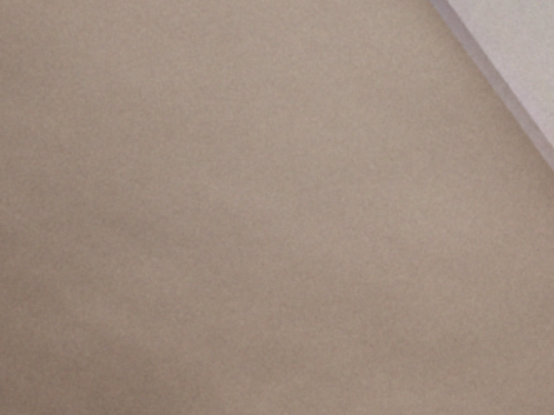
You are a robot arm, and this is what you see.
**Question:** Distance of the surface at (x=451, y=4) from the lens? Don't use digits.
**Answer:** Fifteen centimetres.

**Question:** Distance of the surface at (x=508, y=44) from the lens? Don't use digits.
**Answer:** Fifteen centimetres.

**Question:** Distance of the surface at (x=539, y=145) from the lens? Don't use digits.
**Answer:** Seventeen centimetres.

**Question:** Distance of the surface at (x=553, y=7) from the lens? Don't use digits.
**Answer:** Fifteen centimetres.

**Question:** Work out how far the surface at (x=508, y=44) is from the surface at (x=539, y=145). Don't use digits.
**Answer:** Two centimetres.

